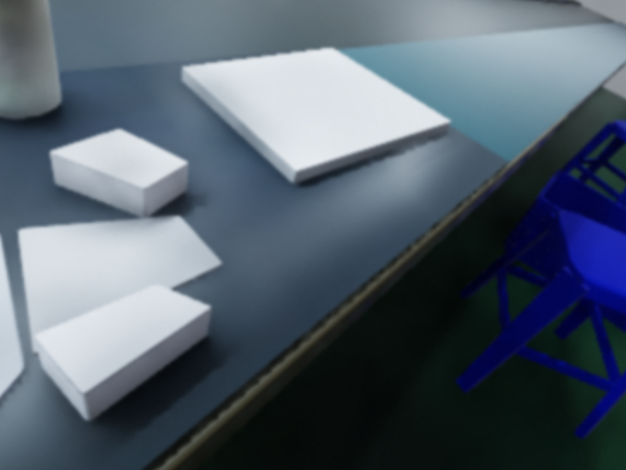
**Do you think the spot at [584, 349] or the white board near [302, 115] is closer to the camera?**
Of the spot at [584, 349] and the white board near [302, 115], the shallower in depth is the white board near [302, 115].

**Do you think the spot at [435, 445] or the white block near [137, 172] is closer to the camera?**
Of the spot at [435, 445] and the white block near [137, 172], the shallower in depth is the white block near [137, 172].

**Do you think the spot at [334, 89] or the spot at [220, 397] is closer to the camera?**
Of the spot at [334, 89] and the spot at [220, 397], the shallower in depth is the spot at [220, 397].

